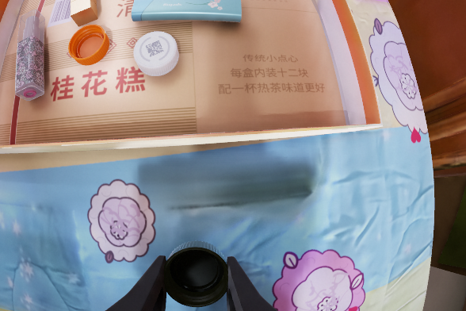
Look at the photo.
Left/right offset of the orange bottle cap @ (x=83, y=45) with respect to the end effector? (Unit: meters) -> Around 0.090 meters left.
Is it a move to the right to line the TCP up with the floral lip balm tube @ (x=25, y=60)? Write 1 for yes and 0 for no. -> 0
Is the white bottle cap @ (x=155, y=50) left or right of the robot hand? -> The answer is left.
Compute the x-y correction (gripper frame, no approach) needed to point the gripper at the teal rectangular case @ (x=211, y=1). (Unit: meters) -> Go 0.009 meters right and 0.131 meters up.
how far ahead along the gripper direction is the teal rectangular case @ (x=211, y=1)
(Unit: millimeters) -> I'd say 106 millimeters.
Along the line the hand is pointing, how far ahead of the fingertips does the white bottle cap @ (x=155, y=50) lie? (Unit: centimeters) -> That'd be 8.3 centimeters.
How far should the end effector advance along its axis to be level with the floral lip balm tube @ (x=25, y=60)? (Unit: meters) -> 0.076 meters or so.
